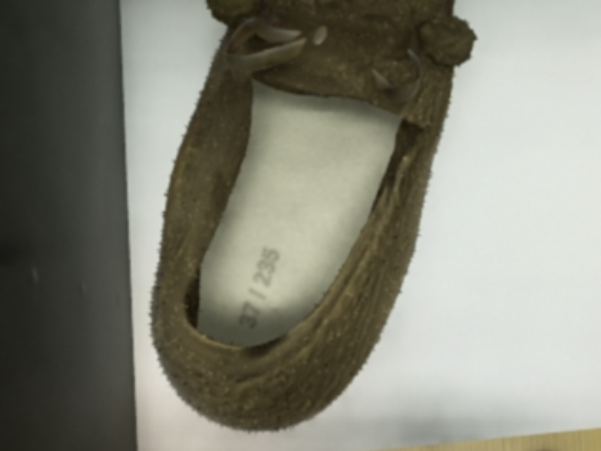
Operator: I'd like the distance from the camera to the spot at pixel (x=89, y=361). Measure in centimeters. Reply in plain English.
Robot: Relative to the camera, the spot at pixel (x=89, y=361) sits at a depth of 23.6cm.
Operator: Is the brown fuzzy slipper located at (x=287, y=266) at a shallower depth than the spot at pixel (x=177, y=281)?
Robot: no
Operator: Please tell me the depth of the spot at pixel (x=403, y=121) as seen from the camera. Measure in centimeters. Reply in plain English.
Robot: The spot at pixel (x=403, y=121) has a depth from the camera of 26.8cm.
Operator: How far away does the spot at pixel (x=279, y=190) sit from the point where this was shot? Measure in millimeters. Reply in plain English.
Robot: The distance between the lens and the spot at pixel (x=279, y=190) is 250mm.
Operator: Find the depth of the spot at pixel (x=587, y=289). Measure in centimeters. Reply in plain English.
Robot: The spot at pixel (x=587, y=289) has a depth from the camera of 25.7cm.
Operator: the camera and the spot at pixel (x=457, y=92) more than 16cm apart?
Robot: yes
